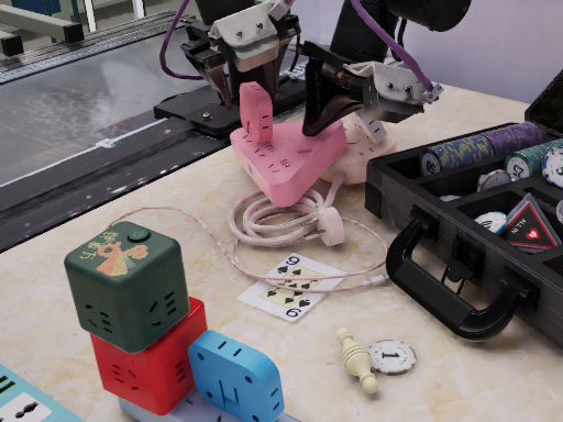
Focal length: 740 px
**Question:** What is the distance between the camera and the coiled pink cable at (324, 222)?
**Answer:** Approximately 70.9 centimetres.

**Question:** What's the depth of the pink triangular socket at (279, 164) in this frame?
**Answer:** Approximately 78.8 centimetres.

**Question:** Is the playing card at (291, 306) more than 28 centimetres from where the picture was taken? Answer yes or no.
**Answer:** Yes.

**Question:** Depth reading at pixel (256, 169)?
**Answer:** Approximately 79.3 centimetres.

**Question:** Between the blue plug at (256, 398) and pixel (256, 169), how far is it?
**Answer:** Approximately 36.4 centimetres.

**Question:** How far away from the viewer does pixel (498, 295) sit?
**Answer:** Approximately 58.4 centimetres.

